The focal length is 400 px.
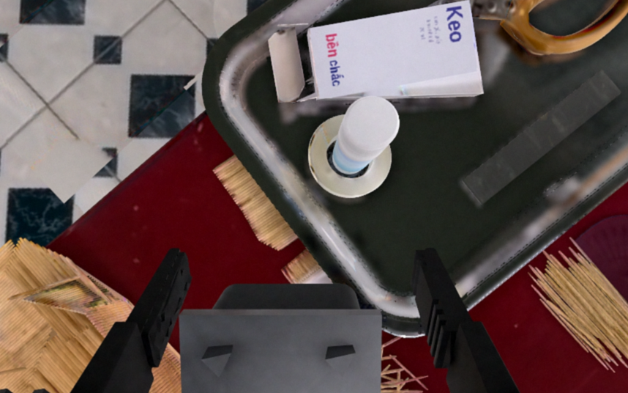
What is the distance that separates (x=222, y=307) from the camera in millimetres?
60

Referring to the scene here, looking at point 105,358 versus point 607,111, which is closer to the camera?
point 105,358

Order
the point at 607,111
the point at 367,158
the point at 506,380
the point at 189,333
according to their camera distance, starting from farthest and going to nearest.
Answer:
the point at 607,111 → the point at 367,158 → the point at 506,380 → the point at 189,333

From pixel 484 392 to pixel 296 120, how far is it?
0.188m

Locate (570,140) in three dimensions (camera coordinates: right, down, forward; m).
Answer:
(0.160, -0.035, 0.250)

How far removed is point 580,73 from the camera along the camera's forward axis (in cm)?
25.3

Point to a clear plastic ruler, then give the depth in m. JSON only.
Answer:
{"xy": [597, 92], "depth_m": 0.250}

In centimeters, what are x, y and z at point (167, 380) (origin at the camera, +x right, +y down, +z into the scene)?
(-7.6, 9.5, 21.2)

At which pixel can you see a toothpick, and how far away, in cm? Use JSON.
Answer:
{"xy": [596, 319], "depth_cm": 24.6}

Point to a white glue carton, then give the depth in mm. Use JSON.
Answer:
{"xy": [417, 55], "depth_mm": 235}

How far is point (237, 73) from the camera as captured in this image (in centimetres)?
24.6

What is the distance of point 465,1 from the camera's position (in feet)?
0.769

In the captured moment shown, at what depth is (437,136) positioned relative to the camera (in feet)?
0.819

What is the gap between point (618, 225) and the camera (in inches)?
9.80

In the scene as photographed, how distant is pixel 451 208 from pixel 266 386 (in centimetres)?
21.3

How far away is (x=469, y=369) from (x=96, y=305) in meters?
0.191

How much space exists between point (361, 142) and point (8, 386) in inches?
9.29

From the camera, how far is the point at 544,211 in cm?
24.1

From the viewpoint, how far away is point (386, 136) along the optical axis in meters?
0.153

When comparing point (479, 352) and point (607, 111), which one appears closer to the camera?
point (479, 352)
